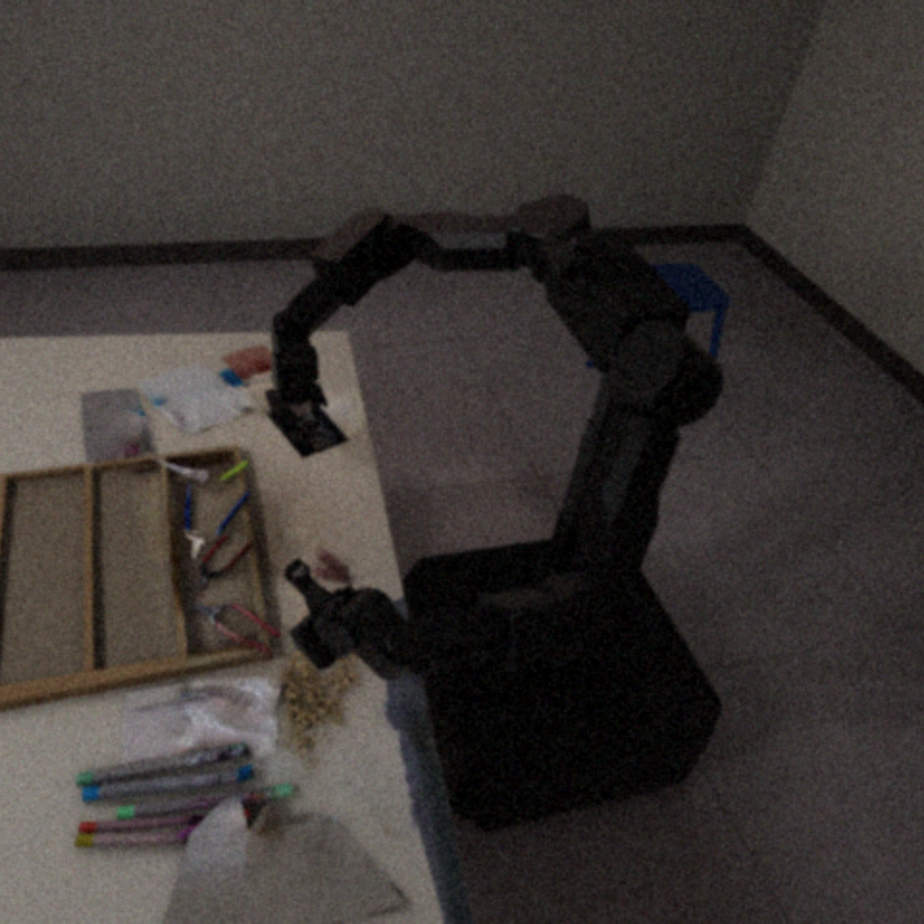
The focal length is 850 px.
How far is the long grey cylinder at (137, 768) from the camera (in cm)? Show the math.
Actual size ≈ 21.7 cm
Edge pixels: (77, 780), (248, 749)
Size in pixels = √((248 - 77)² + (780 - 749)²) = 174 px
Depth = focal length × actual size / size in pixels = 850 × 21.7 / 174 = 106.0 cm
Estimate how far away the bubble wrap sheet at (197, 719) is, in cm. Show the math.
Actual size ≈ 20.7 cm
Edge pixels: (123, 722), (274, 716)
Size in pixels = √((274 - 123)² + (722 - 716)²) = 151 px
Depth = focal length × actual size / size in pixels = 850 × 20.7 / 151 = 116.5 cm
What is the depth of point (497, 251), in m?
1.484
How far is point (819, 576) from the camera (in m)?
2.548
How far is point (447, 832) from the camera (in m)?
1.117
